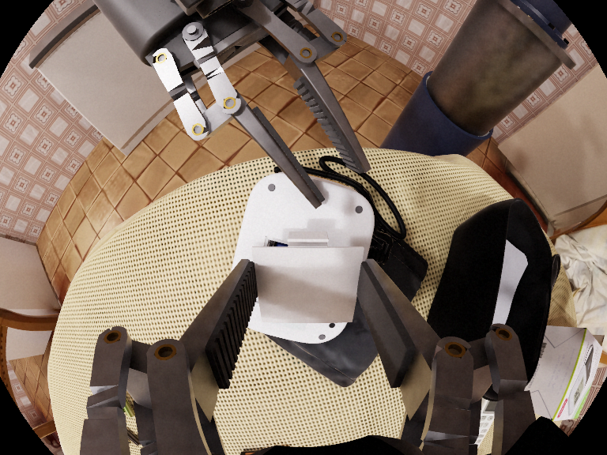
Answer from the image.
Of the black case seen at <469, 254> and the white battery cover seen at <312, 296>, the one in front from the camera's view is the white battery cover.
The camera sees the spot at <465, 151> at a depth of 36 centimetres.
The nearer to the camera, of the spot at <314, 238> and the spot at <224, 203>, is the spot at <314, 238>.
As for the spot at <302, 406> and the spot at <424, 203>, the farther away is the spot at <424, 203>.
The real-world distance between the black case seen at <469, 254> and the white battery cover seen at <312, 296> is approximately 16 centimetres.
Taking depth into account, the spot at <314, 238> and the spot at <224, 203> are 15 centimetres apart.
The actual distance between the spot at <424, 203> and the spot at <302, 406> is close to 25 centimetres.
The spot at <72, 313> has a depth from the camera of 18 centimetres.
